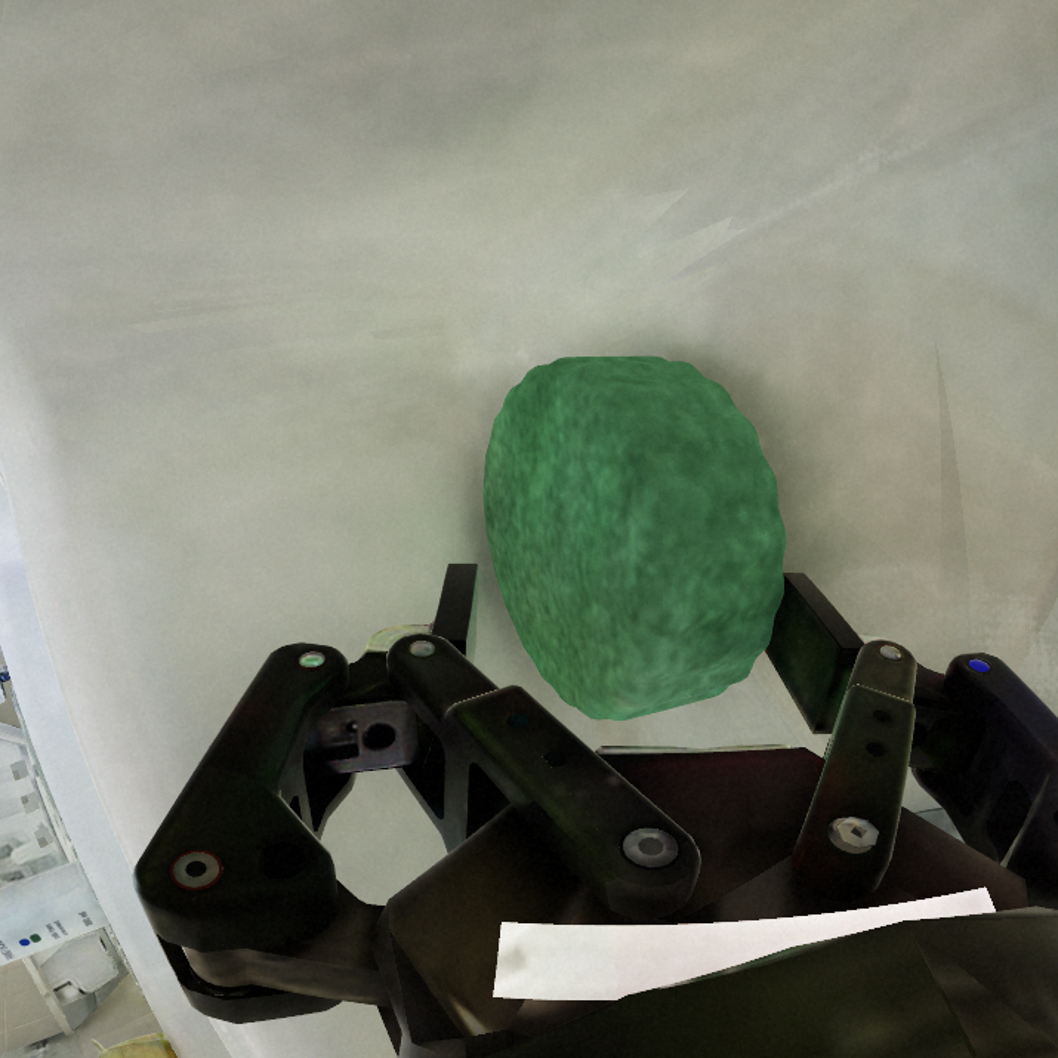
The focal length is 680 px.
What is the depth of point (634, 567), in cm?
14.2
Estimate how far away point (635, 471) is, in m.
0.141
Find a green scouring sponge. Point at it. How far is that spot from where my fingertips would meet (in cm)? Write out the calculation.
Where the fingertips would meet: at (624, 591), depth ≈ 16.7 cm
Green scouring sponge: at (665, 483), depth ≈ 13.7 cm
Ahead = object depth − fingertip depth = 13.7 − 16.7 = -3.0 cm
Right of the fingertips ≈ 0.2 cm
Down from the fingertips ≈ -2.6 cm
Distance = √(ahead² + right² + down²) = √((-3.0)² + 0.2² + (-2.6)²) = 4.0 cm
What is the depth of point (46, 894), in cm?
46.0
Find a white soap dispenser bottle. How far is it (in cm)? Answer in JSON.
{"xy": [15, 916], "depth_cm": 43.2}
